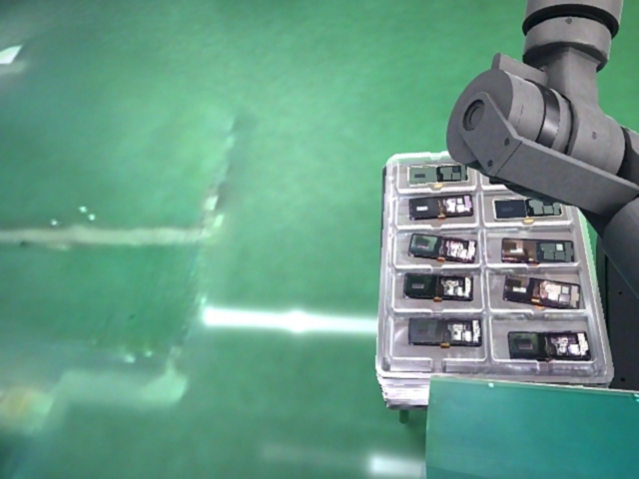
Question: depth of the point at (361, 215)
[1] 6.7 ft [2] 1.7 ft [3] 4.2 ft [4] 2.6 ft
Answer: 1

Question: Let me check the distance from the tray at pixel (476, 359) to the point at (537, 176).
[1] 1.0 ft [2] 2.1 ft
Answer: 2

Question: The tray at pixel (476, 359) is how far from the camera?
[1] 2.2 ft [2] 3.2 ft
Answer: 2

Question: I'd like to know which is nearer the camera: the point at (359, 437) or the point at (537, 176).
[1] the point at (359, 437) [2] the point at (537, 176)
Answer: 2

